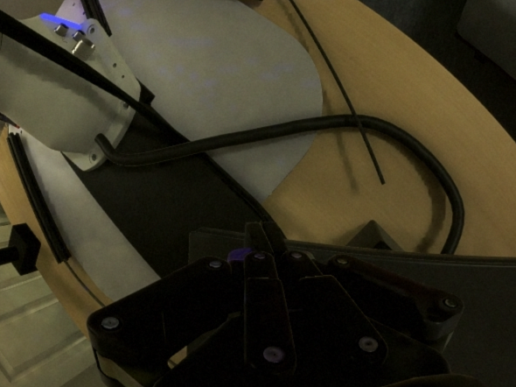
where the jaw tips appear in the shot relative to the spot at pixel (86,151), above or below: below
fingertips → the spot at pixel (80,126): 10.1 inches
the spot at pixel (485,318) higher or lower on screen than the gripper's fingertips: lower
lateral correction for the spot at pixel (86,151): left
